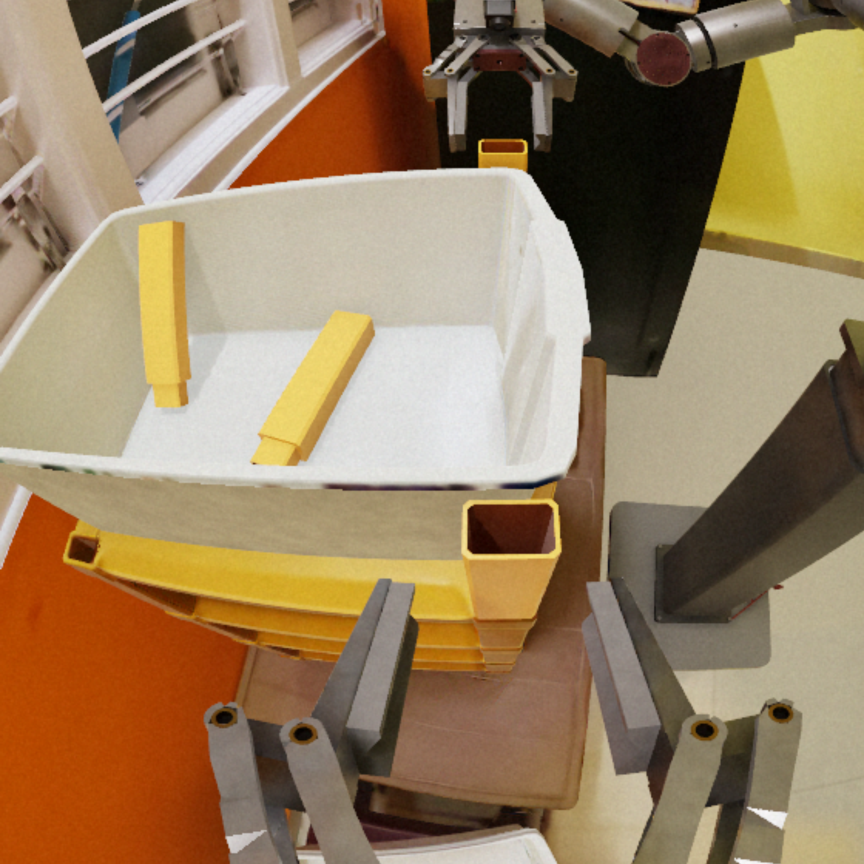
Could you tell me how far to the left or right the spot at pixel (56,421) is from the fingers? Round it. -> 30 cm left
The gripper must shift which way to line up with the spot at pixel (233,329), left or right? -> left
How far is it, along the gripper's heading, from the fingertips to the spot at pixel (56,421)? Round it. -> approximately 10 cm
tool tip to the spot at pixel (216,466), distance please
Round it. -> approximately 12 cm
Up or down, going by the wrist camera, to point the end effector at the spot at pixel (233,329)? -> up
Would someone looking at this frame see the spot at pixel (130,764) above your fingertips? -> no
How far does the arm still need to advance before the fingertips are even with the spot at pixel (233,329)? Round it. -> approximately 26 cm
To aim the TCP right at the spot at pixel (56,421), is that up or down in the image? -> up
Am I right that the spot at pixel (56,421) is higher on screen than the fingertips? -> yes
